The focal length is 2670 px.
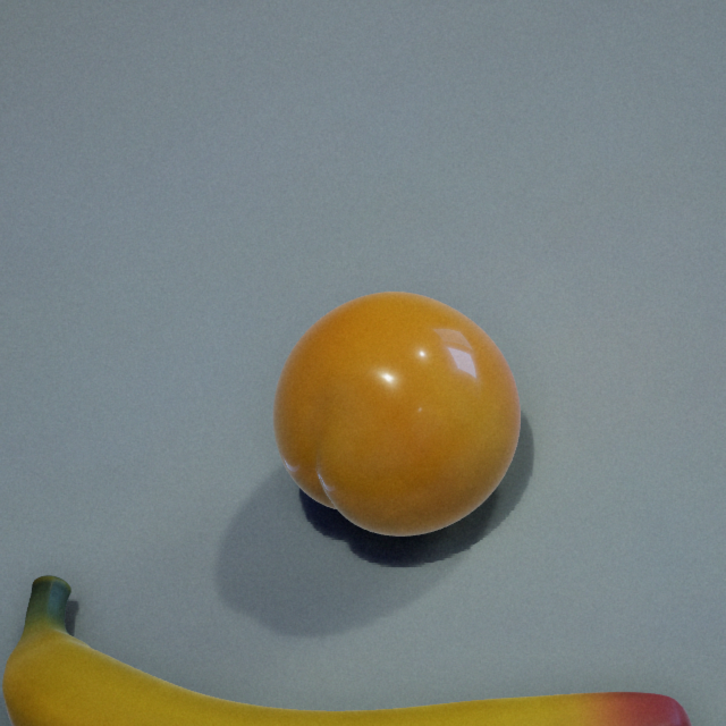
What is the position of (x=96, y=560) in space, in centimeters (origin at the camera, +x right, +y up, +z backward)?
(-6.9, -5.2, -69.6)

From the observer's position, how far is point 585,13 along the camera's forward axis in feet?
2.54

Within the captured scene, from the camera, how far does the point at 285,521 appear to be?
685mm

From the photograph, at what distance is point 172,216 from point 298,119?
47 mm

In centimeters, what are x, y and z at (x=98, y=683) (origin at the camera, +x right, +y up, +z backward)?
(-6.2, -7.5, -62.6)

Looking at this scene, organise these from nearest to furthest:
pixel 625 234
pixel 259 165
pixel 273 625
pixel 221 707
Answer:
1. pixel 221 707
2. pixel 273 625
3. pixel 625 234
4. pixel 259 165

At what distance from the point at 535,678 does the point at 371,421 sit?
72mm

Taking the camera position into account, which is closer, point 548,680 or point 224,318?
point 548,680

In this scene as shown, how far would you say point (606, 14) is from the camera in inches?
30.33

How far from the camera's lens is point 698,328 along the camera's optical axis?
684 mm

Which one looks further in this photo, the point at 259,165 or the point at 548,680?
the point at 259,165

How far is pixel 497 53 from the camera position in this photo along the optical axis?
0.77 m

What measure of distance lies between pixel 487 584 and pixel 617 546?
3.3 cm

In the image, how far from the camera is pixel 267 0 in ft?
2.69

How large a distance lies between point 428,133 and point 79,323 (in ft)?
0.37

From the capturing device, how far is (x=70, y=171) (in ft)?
2.62

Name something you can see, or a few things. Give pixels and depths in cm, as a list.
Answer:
- round fruit (388, 365): 63.5 cm

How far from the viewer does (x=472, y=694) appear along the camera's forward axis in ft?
2.08
